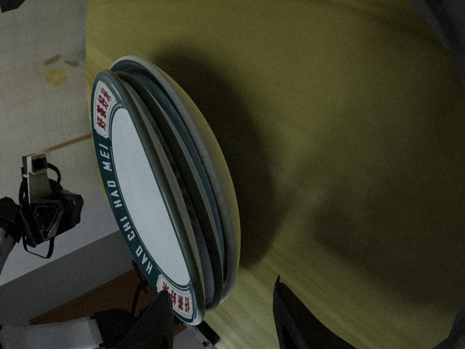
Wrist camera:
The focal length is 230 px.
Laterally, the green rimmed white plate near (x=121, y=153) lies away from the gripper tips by 85 mm to the left.
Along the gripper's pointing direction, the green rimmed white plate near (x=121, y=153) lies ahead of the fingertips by 116 mm.
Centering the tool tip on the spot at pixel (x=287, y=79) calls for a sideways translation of 33 mm to the right.
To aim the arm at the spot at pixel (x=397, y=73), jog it 67 mm to the right and 96 mm up.
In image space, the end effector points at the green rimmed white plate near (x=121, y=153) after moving up.
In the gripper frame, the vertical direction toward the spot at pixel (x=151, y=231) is down.
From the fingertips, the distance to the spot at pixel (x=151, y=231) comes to 112 mm.
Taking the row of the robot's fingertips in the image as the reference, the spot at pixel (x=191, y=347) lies below it.
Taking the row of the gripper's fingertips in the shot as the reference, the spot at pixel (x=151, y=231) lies above it.
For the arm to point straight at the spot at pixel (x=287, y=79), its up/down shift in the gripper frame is 89 mm up.
